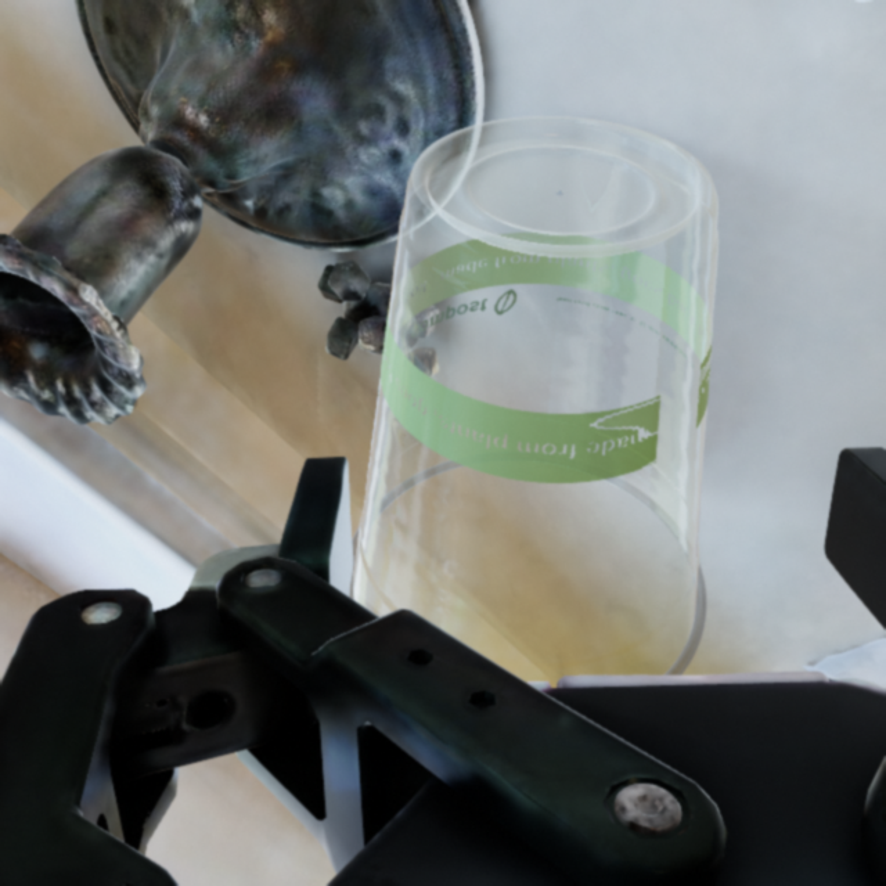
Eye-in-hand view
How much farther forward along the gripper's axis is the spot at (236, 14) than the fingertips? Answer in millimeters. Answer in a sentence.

Along the gripper's pointing direction, the spot at (236, 14) lies ahead of the fingertips by 37mm.

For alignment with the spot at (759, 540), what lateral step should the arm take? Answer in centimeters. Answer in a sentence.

With respect to the gripper tips, the lateral displacement of the spot at (759, 540) is 6.4cm right.

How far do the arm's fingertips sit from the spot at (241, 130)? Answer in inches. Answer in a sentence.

The gap from the gripper tips to the spot at (241, 130) is around 3.6in.

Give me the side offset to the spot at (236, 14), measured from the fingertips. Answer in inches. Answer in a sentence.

To line the gripper up with the spot at (236, 14), it needs to move 2.5in left.

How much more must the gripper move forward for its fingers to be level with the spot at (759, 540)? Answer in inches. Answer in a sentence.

The spot at (759, 540) lies ahead of the gripper tips, along the gripper axis, by 2.6in.

